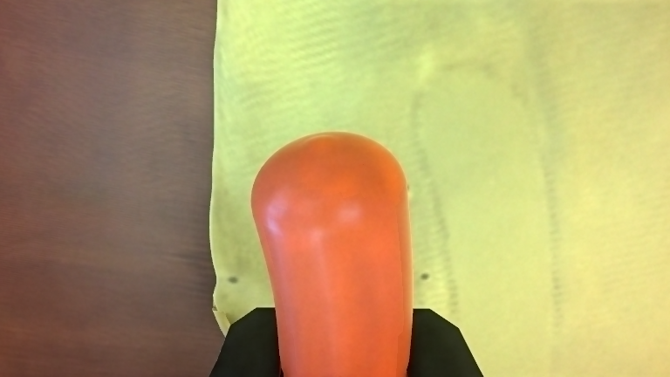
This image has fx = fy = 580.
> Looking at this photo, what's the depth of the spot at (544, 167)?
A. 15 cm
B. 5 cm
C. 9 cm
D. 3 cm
A.
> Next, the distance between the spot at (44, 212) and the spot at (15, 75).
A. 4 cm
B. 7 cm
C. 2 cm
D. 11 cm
A.
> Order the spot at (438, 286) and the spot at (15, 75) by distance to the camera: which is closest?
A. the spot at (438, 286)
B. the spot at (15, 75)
B.
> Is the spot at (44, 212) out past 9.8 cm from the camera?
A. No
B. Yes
B.
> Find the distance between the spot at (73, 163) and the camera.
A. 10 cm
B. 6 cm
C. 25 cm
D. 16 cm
D.
